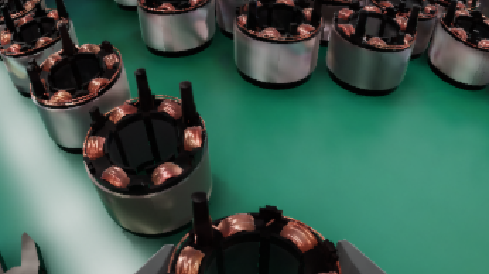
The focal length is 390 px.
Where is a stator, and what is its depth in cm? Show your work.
Position in the image: (289, 55)
Edges: (234, 40), (319, 42)
Size in the image = √((319 - 234)² + (42 - 40)²) = 85 px
True size ≈ 4.6 cm
Distance from the camera = focal length × true size / size in the image = 390 × 4.6 / 85 = 21.1 cm
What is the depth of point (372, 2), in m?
0.233
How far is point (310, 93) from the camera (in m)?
0.216
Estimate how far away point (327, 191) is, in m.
0.171
